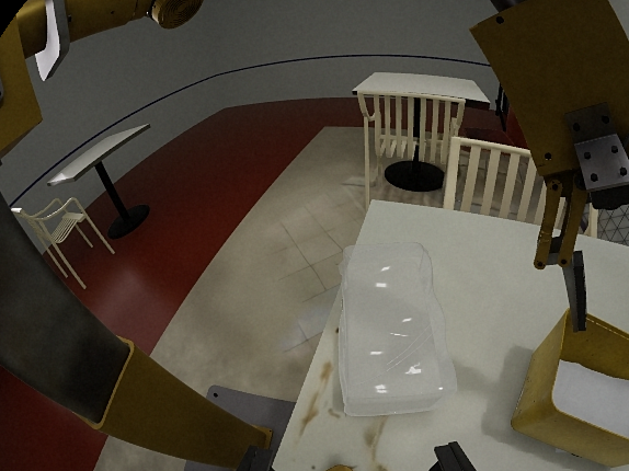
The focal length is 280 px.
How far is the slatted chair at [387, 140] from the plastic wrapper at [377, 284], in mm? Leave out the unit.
1259
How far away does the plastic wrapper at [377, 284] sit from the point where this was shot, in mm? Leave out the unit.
299
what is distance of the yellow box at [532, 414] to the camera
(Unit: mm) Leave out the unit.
199
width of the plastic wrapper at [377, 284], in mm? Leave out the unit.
107
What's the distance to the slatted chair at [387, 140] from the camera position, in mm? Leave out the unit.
1366
